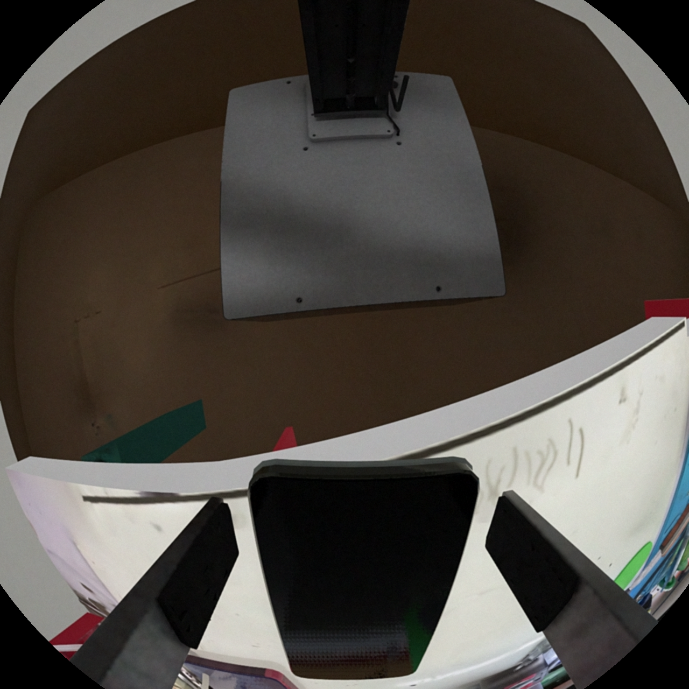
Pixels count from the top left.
Input: How far to the side of the end effector does pixel (456,464) lie? A rough figure will do. Tell me briefly.
Output: Something like 1 inch right.
Input: Describe the move, relative to the hand, that would put the fingertips at pixel (399,466). A rough figure will do. Reply in plain English.
Output: 0 inches right, 1 inch up and 0 inches forward in the gripper frame.
Input: Do we move right or left to line up with pixel (416,462)? Answer in a sentence.
Output: I'm going with right.
